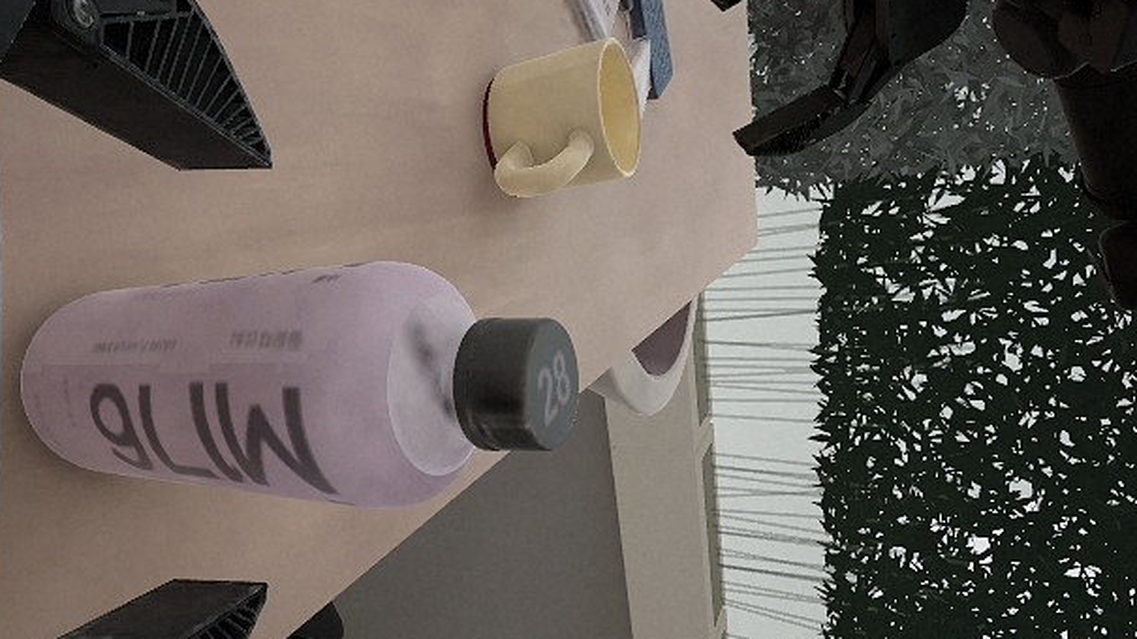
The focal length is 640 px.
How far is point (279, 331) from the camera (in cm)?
14.3
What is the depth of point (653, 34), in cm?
77.2
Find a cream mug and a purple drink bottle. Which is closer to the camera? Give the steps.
Cream mug: pixel (579, 119), depth ≈ 41.9 cm
Purple drink bottle: pixel (222, 399), depth ≈ 14.9 cm
Compare the depths: 14.9 < 41.9
Closer: purple drink bottle
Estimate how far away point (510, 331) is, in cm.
13.5
